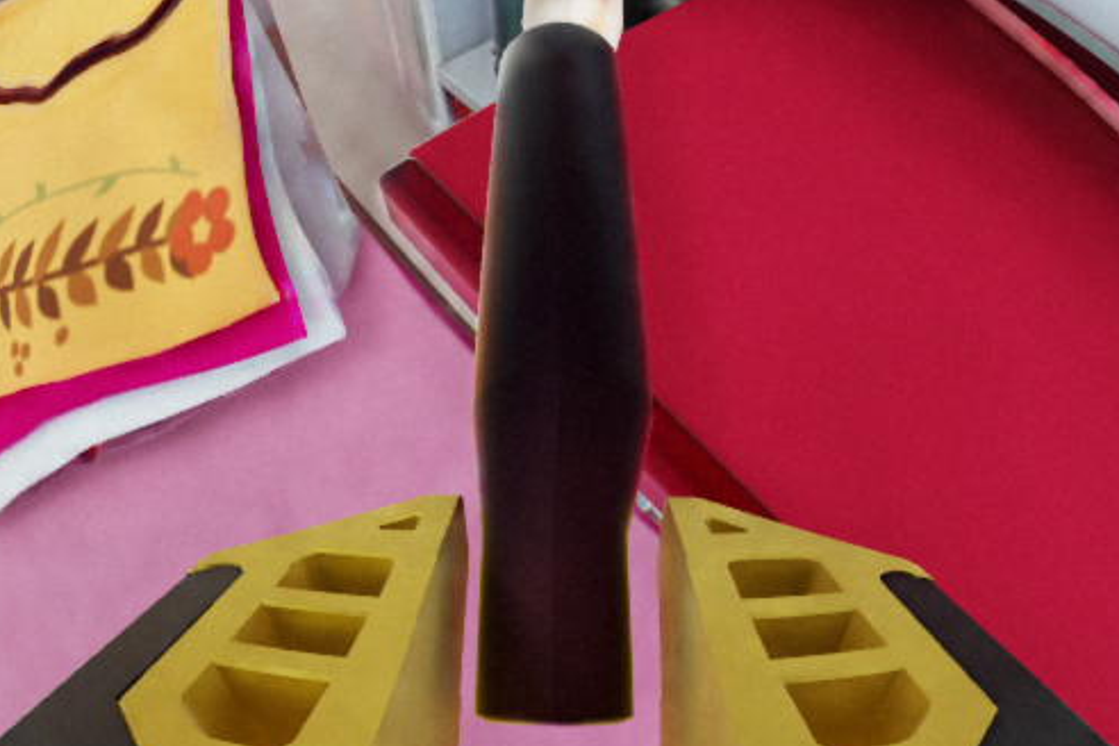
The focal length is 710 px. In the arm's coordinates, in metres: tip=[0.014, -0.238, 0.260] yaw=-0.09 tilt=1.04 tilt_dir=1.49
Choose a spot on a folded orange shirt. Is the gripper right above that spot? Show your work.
Folded orange shirt: pixel (10, 114)
Spot straight below the gripper: (565, 633)
Gap right in the picture: about -0.274 m
Gap up in the picture: about 0.184 m
Picture right, in the arm's axes = (cos(yaw), sin(yaw)) = (cos(-0.09), sin(-0.09)) = (0.996, -0.090)
Picture up, in the arm's axes = (-sin(yaw), cos(yaw)) = (0.090, 0.996)
Move = gap right * picture right + gap up * picture up = -0.274 * (0.996, -0.090) + 0.184 * (0.090, 0.996) = (-0.256, 0.208) m
New position = tip + move = (0.014, -0.238) + (-0.256, 0.208) = (-0.242, -0.030) m
Length of the move = sqrt((-0.256)^2 + 0.208^2) = 0.330 m
Lined up (within 0.02 m)? 0.330 >= 0.02, so no
